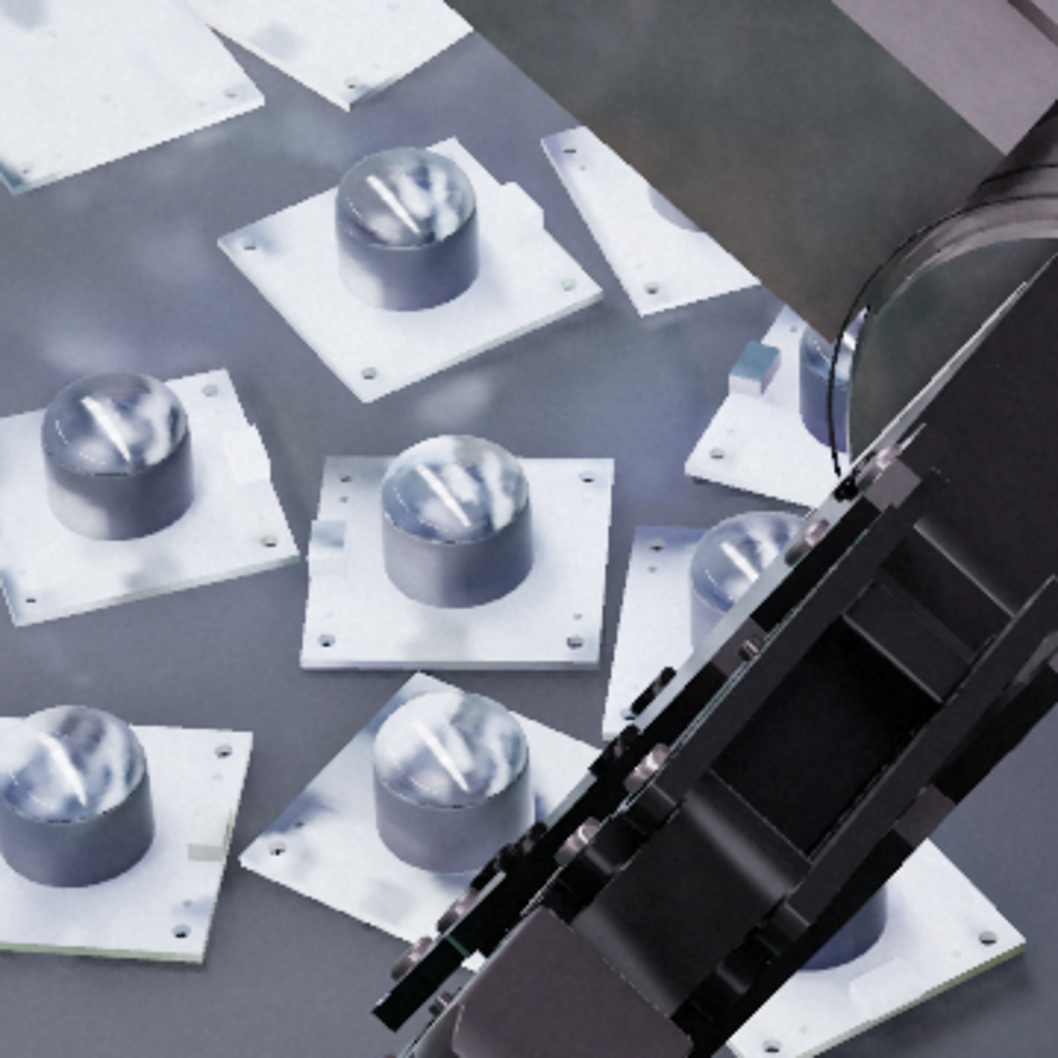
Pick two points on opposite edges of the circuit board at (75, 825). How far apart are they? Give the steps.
Actual span ≈ 3.3 cm
Edge pixels: (56, 951), (94, 708)
Span in pixels = √((94 − 56)² + (951 − 708)²) = 246 px
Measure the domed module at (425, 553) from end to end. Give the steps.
Actual span ≈ 4.2 cm
Edge pixels: (308, 545), (604, 567)
Span in pixels = √((604 − 308)² + (567 − 545)²) = 297 px
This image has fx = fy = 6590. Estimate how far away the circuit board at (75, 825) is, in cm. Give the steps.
Depth = focal length × actual span ÷ span in pixels = 6590 × 3.3 ÷ 246 = 88.4 cm
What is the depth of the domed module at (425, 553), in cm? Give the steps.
Depth = focal length × actual span ÷ span in pixels = 6590 × 4.2 ÷ 297 = 93.2 cm
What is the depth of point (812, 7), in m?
0.670
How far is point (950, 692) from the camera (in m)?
0.574
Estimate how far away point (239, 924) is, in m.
0.875
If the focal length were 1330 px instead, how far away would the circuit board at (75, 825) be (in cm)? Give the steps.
Depth = focal length × actual span ÷ span in pixels = 1330 × 3.3 ÷ 246 = 17.8 cm
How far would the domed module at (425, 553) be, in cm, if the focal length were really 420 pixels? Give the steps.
Depth = focal length × actual span ÷ span in pixels = 420 × 4.2 ÷ 297 = 5.9 cm
